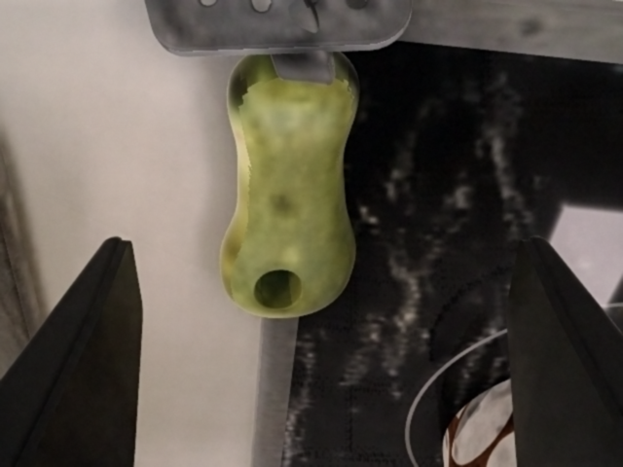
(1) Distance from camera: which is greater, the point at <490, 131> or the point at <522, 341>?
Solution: the point at <490, 131>
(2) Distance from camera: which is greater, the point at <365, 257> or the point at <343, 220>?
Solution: the point at <365, 257>
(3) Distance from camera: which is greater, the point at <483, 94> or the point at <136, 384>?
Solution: the point at <483, 94>
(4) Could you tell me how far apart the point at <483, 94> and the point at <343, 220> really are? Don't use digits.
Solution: three centimetres
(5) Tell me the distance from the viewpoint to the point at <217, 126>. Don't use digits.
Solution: thirteen centimetres
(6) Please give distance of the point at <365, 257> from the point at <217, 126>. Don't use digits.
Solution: four centimetres
